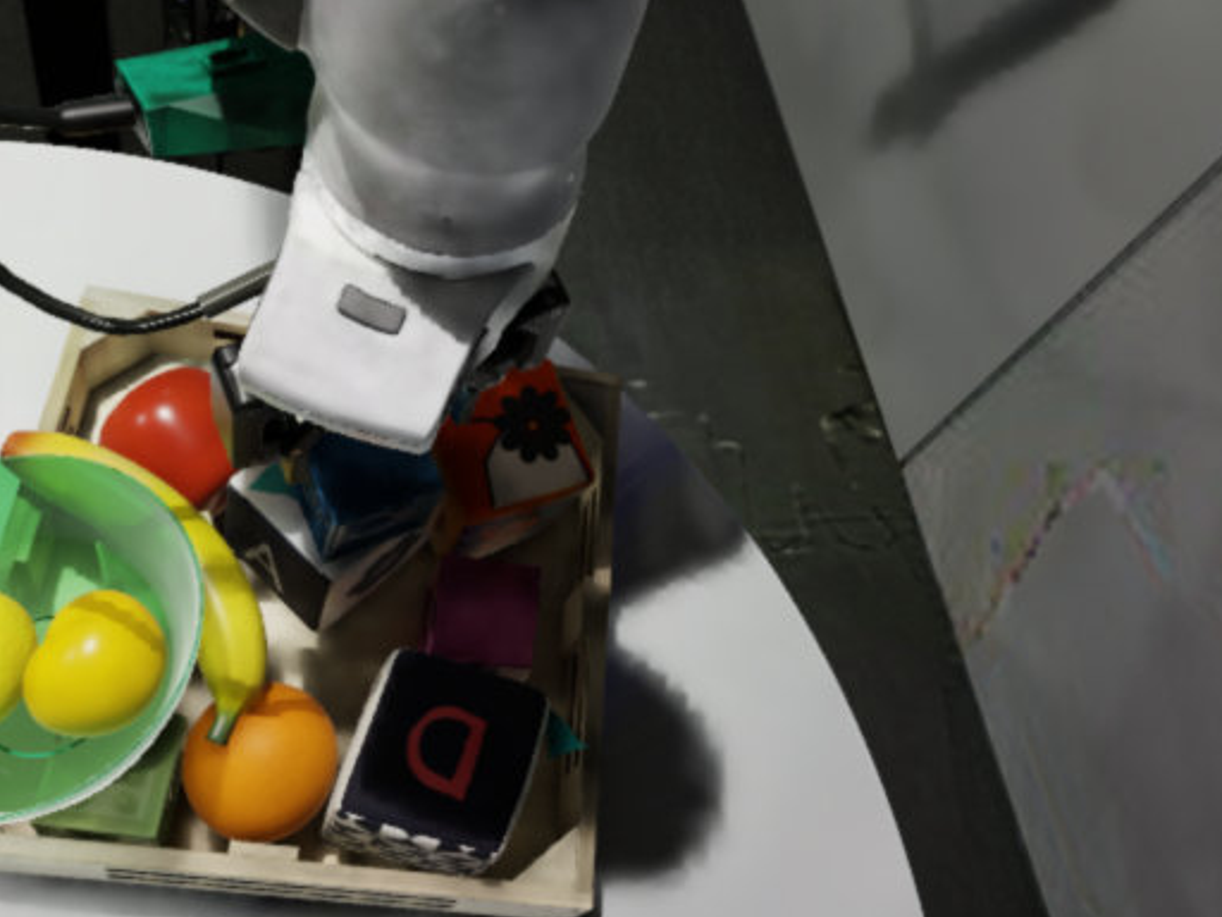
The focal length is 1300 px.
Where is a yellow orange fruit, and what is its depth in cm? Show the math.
Position in the image: (94, 681)
Edge pixels: (45, 637), (152, 700)
Size in the image = sqrt((152 - 45)^2 + (700 - 637)^2) = 124 px
Actual size: about 5.2 cm
Depth = focal length * actual size / size in the image = 1300 * 5.2 / 124 = 54.5 cm
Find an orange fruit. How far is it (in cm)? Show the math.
Position in the image: (270, 782)
Edge pixels: (241, 715), (290, 835)
Size in the image = sqrt((290 - 241)^2 + (835 - 715)^2) = 130 px
Actual size: about 6.1 cm
Depth = focal length * actual size / size in the image = 1300 * 6.1 / 130 = 61.0 cm
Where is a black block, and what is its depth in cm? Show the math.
Position in the image: (454, 772)
Edge pixels: (427, 869), (492, 673)
Size in the image = sqrt((492 - 427)^2 + (869 - 673)^2) = 206 px
Actual size: about 9.5 cm
Depth = focal length * actual size / size in the image = 1300 * 9.5 / 206 = 60.0 cm
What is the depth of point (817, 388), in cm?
173.9
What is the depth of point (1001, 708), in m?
1.509
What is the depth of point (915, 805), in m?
1.482
